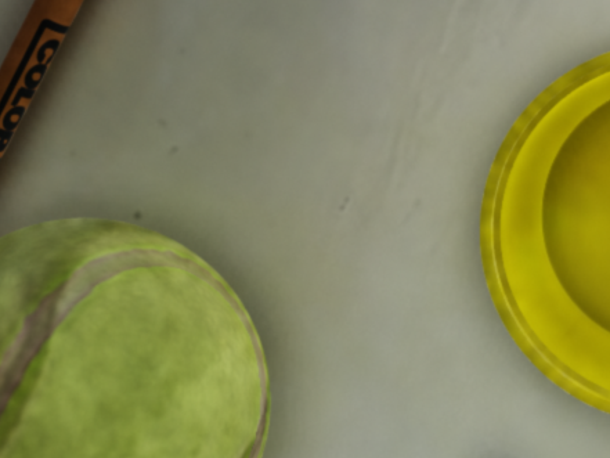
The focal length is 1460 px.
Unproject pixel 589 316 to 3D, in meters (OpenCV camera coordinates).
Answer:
(0.050, 0.015, 0.253)

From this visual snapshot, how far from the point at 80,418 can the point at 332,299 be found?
0.07 metres

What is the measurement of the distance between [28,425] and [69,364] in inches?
0.43

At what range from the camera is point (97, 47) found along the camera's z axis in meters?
0.28

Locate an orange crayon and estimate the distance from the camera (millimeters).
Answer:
(36,46), 275 millimeters

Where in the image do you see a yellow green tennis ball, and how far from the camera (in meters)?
(130, 345), 0.226 meters

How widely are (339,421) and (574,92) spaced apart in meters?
0.08

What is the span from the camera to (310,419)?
0.908 ft

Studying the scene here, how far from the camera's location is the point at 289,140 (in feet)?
0.89

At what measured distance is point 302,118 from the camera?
270mm

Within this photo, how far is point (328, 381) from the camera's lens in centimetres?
27.5

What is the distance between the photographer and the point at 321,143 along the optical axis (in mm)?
270

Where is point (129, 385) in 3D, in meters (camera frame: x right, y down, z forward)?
(-0.027, 0.024, 0.224)

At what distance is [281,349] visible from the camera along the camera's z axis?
27.7cm

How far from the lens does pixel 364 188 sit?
0.27 m
